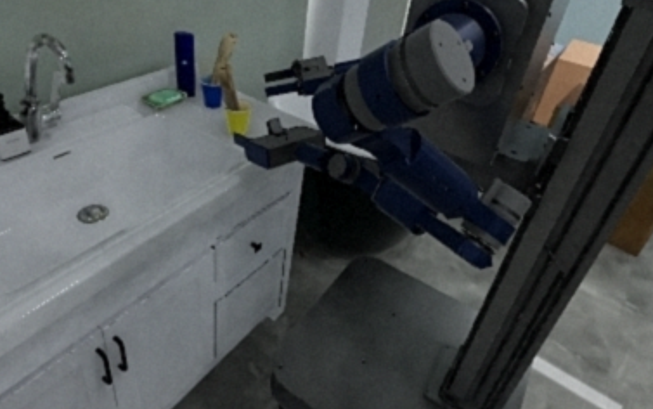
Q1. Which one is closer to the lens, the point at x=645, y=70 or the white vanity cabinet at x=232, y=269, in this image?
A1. The point at x=645, y=70.

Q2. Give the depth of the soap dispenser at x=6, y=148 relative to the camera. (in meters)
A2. 0.904 m.

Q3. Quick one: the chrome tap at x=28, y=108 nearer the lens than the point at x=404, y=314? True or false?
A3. True.

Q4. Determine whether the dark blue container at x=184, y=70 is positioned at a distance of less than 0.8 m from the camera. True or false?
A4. False.

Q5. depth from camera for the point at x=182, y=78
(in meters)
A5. 1.242 m.

